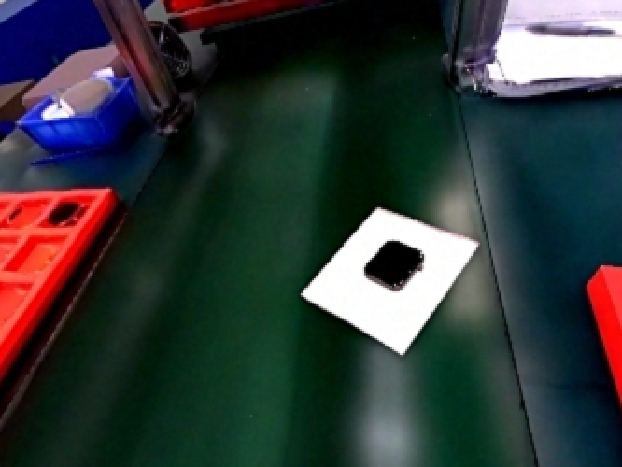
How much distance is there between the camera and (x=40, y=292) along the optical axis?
0.314 metres

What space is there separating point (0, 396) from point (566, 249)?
47.8 centimetres

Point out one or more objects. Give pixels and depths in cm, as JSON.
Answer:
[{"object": "white paper square", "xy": [367, 297], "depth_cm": 29.7}, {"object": "blue bin", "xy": [45, 122], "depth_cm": 50.8}]

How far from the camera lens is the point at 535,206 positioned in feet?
1.121

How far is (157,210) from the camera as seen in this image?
0.415 metres

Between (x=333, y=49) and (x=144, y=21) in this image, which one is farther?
(x=333, y=49)

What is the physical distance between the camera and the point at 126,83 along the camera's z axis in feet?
1.810

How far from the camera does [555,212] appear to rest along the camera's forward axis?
1.098 feet

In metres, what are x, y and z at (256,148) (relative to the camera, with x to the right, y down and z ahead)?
(-0.083, -0.108, 0.475)

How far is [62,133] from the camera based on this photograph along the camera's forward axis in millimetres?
523

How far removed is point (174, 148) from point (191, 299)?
279 millimetres

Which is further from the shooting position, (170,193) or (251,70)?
(251,70)

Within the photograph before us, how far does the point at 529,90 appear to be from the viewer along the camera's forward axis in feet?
1.470

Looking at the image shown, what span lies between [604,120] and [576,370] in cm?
27.6

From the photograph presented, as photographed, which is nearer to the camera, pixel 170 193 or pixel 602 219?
pixel 602 219

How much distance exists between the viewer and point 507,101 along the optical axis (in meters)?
0.454

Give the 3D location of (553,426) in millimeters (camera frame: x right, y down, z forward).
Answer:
(132, 113, 223)

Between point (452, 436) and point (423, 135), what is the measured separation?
319 mm
